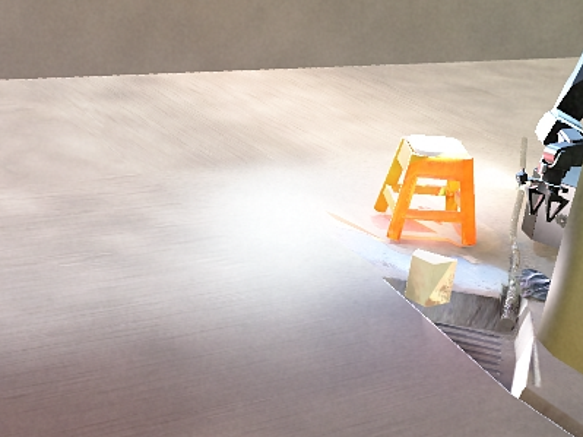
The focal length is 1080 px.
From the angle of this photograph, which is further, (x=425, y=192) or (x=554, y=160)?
(x=425, y=192)

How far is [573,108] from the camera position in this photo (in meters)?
3.310

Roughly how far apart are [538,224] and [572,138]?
18.16 inches

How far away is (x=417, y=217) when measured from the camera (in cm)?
339.9

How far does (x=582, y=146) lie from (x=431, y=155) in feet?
1.682

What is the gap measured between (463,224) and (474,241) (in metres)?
0.065

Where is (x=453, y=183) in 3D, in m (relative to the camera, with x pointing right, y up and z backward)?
(0.536, 0.116, -3.603)

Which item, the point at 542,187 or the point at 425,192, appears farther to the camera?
the point at 425,192

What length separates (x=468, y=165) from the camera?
338.4cm

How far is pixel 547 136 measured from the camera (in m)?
3.173

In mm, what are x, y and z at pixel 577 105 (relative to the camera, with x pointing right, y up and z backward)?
(866, 341, -3306)

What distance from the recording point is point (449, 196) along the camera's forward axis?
3633 millimetres

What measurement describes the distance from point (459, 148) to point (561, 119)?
0.358 metres

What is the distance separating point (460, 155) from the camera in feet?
11.122

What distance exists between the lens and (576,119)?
3.320 m

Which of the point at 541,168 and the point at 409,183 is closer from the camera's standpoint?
the point at 541,168

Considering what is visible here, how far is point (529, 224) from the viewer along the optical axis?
3.475 metres

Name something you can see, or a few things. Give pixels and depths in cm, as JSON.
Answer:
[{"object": "plastic stool", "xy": [450, 157], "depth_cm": 338.6}]
